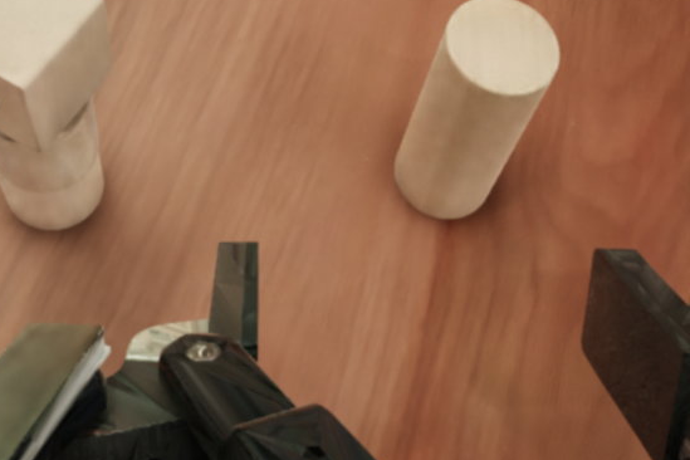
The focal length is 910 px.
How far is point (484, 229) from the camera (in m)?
0.284
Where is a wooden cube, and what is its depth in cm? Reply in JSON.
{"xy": [58, 45], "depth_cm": 19.0}
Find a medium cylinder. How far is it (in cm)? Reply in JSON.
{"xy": [82, 145], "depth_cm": 22.9}
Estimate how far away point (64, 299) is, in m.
0.260
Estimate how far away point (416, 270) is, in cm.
27.6
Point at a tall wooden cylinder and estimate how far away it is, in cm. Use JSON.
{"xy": [473, 78], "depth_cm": 23.4}
